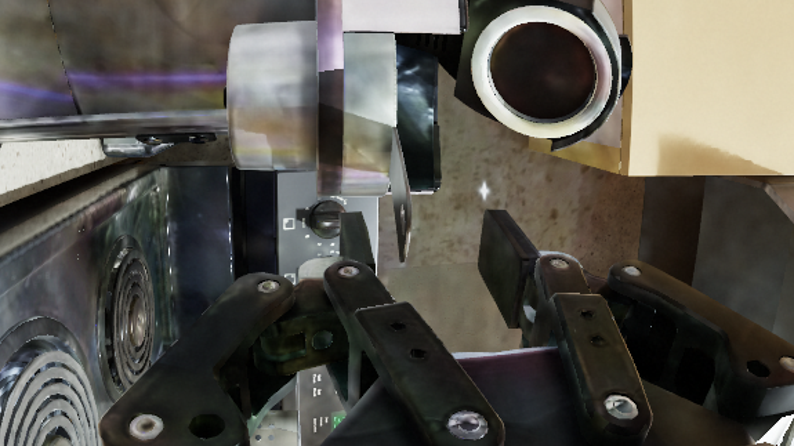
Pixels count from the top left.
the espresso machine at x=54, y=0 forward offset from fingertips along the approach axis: 13.7 cm
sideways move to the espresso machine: Left by 17.6 cm
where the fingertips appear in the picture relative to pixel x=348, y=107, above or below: Below
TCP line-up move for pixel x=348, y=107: Left by 1.9 cm, up by 3.1 cm
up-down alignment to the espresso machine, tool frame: Up by 8.1 cm
